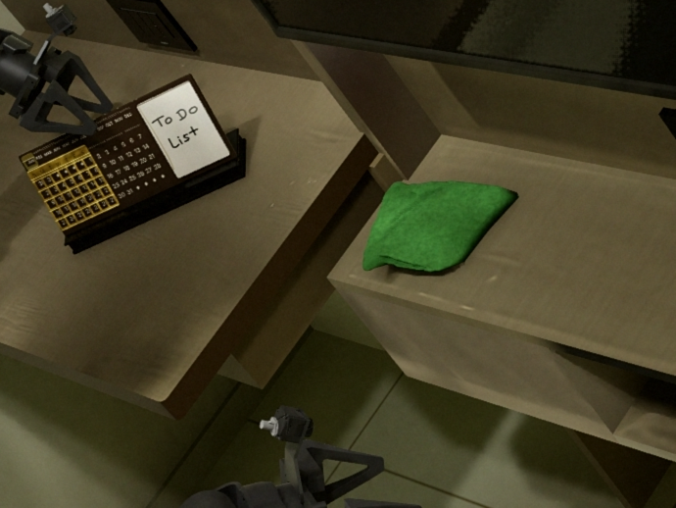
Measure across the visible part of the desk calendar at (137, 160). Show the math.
Physical span ≈ 14.3 cm
Opposite edges: (113, 109), (163, 213)
Span in the image = √((163 − 113)² + (213 − 109)²) = 115 px
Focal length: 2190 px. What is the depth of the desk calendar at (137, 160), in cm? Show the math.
Depth = focal length × physical span / span in the image = 2190 × 14.3 / 115 = 272.3 cm
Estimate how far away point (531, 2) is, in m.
1.995
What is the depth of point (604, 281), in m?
2.322
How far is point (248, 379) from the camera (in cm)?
259.2
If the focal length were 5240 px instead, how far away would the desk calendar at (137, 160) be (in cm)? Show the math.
Depth = focal length × physical span / span in the image = 5240 × 14.3 / 115 = 651.6 cm
